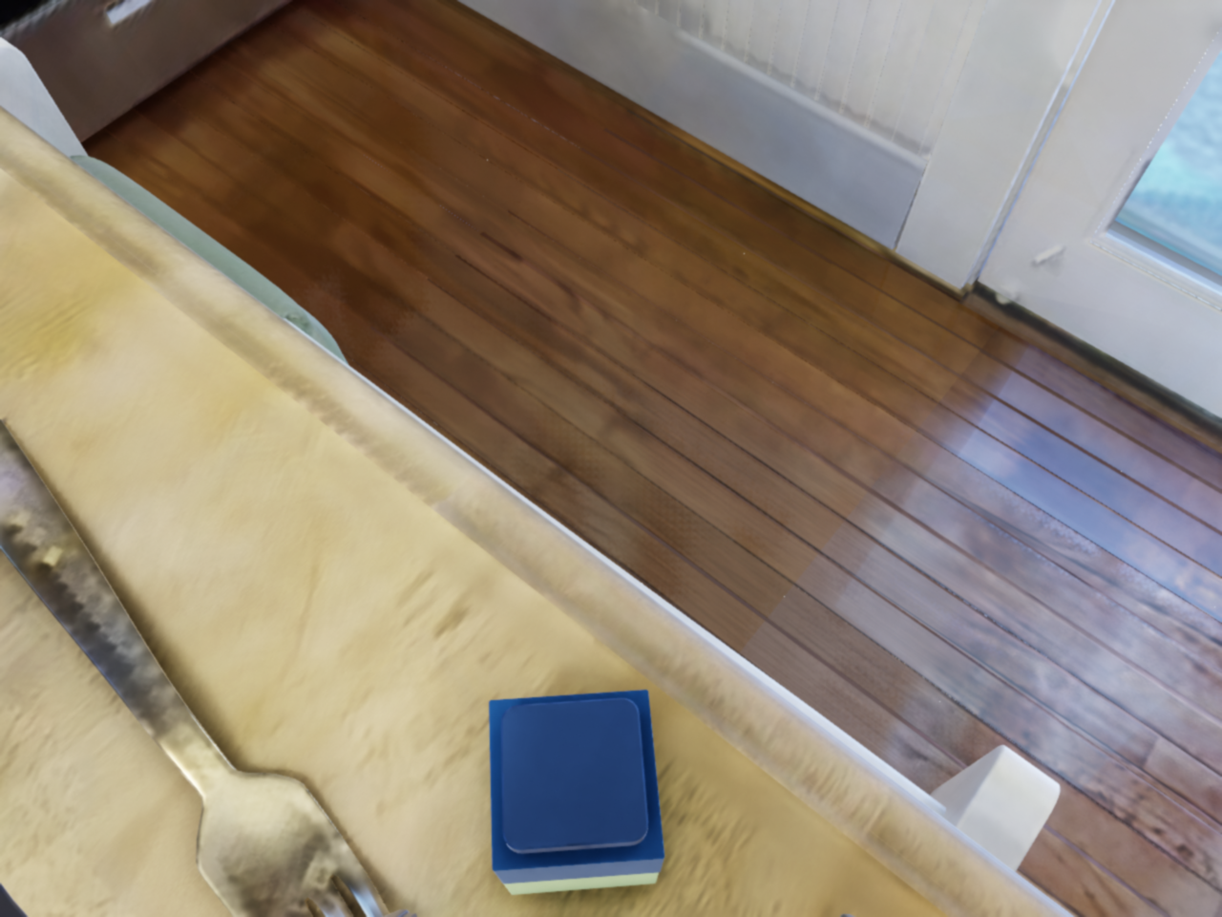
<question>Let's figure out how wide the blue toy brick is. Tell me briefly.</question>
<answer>Probably around 3 cm.</answer>
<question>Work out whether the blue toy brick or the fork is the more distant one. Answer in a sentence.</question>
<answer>It's the fork.</answer>
